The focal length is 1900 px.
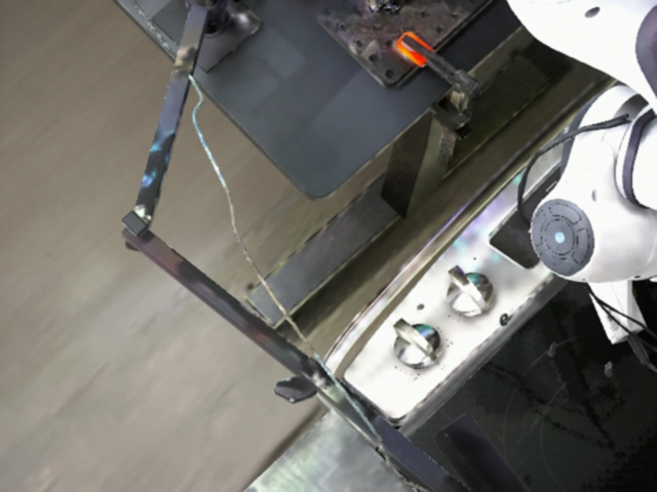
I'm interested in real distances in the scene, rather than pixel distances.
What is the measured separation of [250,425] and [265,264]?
0.850ft

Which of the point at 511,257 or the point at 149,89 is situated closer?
the point at 511,257

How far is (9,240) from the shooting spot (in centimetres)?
299.9

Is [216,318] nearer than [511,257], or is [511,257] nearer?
[511,257]

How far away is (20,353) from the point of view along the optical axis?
9.669 ft

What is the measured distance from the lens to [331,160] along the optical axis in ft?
6.785

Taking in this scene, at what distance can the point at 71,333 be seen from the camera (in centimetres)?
295.8

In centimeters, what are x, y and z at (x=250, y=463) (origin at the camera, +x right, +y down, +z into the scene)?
(-11.9, 33.4, 290.5)

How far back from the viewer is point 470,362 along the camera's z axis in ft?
6.590

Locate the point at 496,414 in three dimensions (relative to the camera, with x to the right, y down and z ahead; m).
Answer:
(0.176, 0.177, 1.993)

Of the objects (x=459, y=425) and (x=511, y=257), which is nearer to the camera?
(x=459, y=425)

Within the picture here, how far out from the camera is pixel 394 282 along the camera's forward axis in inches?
86.80

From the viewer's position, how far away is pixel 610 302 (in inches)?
73.19

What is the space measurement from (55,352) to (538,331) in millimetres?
1135

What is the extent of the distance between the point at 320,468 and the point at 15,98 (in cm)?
128.5

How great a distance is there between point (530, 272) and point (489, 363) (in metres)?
0.113

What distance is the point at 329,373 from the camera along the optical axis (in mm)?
1835
